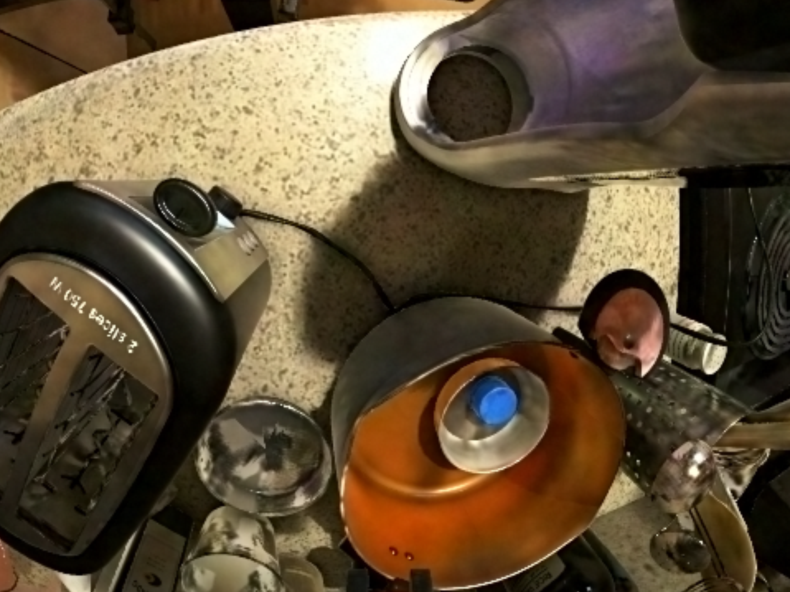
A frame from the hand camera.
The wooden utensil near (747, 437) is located 28 centimeters from the end effector's fingertips.
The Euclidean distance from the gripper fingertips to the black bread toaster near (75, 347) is 16 centimeters.
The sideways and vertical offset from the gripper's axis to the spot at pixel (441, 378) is 6 centimeters to the right and 2 centimeters up.
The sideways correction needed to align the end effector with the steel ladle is 20 centimeters to the right.
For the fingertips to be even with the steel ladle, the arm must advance 9 centimeters.
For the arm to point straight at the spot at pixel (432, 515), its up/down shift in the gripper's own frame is 12 centimeters down.
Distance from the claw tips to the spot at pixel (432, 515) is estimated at 29 centimeters.
